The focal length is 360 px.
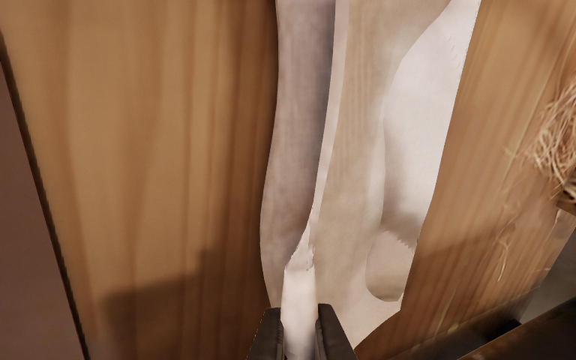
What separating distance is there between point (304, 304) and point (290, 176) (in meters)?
0.033

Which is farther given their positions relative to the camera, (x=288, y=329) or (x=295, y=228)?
(x=295, y=228)

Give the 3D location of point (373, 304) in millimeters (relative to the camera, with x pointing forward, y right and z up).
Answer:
(146, 35, -51)

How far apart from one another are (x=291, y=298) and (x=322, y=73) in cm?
5.5

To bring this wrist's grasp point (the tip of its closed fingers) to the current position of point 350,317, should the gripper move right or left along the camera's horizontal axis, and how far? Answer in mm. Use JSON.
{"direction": "right", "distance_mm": 22}

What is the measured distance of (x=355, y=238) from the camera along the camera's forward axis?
116 millimetres

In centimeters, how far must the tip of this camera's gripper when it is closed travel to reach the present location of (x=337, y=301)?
2.9

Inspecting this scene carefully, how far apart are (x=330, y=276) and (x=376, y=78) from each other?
0.199 ft

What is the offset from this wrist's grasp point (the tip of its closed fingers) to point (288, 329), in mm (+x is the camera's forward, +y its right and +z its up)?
(-14, -3, 3)

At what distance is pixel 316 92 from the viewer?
89 mm

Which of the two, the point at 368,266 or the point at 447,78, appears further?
the point at 368,266

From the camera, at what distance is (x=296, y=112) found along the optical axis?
0.090m

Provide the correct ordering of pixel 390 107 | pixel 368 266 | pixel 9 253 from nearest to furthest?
pixel 9 253 < pixel 390 107 < pixel 368 266

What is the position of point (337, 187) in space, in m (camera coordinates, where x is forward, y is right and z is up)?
(0.094, 0.013, -0.002)

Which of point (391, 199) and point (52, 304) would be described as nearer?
point (52, 304)

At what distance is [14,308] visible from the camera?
8.3 centimetres

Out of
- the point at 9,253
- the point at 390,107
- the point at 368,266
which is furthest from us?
the point at 368,266

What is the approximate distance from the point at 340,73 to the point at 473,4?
0.056m

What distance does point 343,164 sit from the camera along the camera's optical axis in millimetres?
91

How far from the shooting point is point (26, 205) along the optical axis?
0.073m

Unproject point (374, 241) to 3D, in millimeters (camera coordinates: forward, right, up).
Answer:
(128, 31, -22)

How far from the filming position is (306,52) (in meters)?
0.083

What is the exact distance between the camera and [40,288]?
0.273 ft

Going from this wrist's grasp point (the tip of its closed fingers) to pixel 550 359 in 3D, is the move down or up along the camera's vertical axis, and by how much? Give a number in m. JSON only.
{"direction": "down", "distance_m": 0.064}

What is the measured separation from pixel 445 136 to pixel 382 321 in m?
0.083

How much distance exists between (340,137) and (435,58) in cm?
4.1

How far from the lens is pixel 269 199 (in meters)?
0.100
